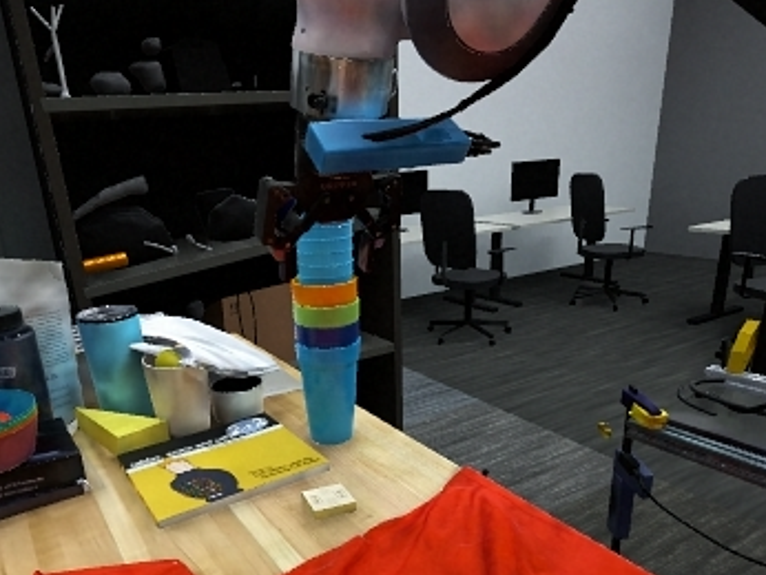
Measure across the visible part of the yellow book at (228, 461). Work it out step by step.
True size: about 22.6 cm
Opposite edges: (137, 492), (298, 438)
Size in the image = sqrt((298 - 137)^2 + (492 - 438)^2) = 170 px
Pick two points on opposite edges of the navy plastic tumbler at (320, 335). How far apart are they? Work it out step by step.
True size: about 8.4 cm
Opposite edges: (294, 336), (358, 334)
Size in the image = sqrt((358 - 294)^2 + (336 - 334)^2) = 64 px
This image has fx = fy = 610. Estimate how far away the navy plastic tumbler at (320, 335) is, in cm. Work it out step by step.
Distance = focal length * true size / size in the image = 610 * 8.4 / 64 = 80.1 cm
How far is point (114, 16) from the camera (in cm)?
172.1
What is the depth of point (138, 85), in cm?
180.0
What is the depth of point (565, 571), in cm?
58.5
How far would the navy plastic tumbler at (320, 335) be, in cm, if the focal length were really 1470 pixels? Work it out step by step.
Distance = focal length * true size / size in the image = 1470 * 8.4 / 64 = 192.9 cm
